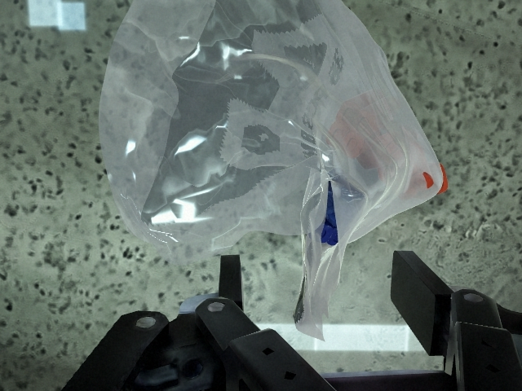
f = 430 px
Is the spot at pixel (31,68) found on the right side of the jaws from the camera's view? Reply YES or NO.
NO
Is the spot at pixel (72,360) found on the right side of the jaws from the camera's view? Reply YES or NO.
NO
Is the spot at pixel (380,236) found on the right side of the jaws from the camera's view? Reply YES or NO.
YES
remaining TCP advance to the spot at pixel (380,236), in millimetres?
49 mm
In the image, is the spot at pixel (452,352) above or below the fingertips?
below
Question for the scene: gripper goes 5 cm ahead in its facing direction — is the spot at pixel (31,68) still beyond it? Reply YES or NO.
YES
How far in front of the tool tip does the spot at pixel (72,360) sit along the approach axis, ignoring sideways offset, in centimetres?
3.8 cm
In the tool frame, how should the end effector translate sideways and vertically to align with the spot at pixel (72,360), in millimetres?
115 mm left and 64 mm down
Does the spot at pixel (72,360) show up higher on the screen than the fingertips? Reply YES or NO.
NO
